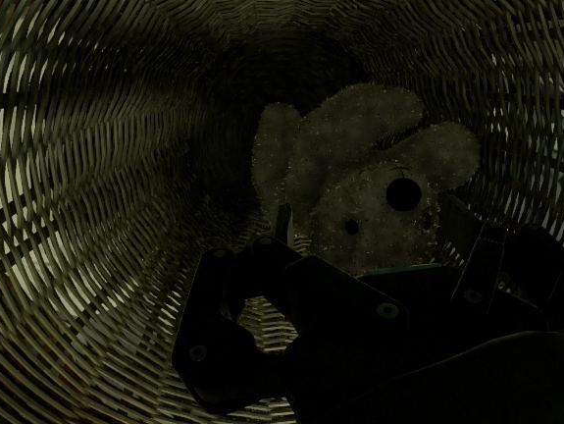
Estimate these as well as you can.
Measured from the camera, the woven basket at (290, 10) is 17.2 centimeters away.
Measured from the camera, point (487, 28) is 9.0 centimeters away.
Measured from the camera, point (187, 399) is 13.2 centimeters away.
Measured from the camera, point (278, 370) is 7.1 centimeters away.
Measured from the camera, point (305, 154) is 15.5 centimeters away.
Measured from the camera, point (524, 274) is 10.0 centimeters away.
